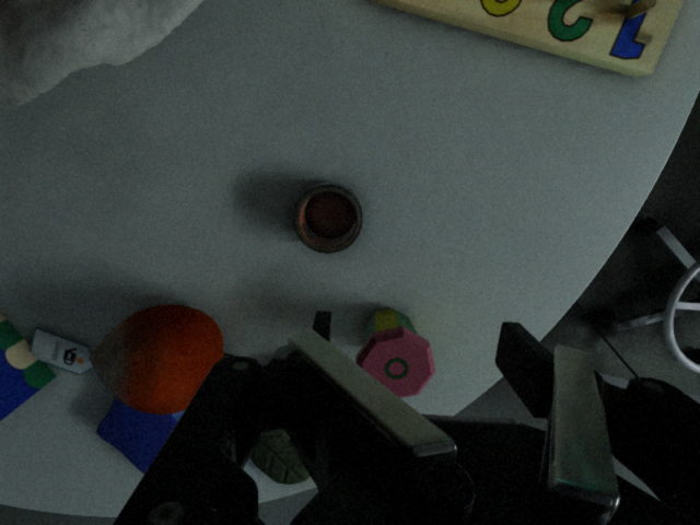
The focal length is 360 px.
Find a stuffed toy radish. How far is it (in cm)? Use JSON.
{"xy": [156, 373], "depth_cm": 22.5}
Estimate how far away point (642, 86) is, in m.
0.239
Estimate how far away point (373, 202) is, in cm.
26.3
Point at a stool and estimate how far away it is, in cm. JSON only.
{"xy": [680, 253], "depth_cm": 123.9}
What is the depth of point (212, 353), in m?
0.248
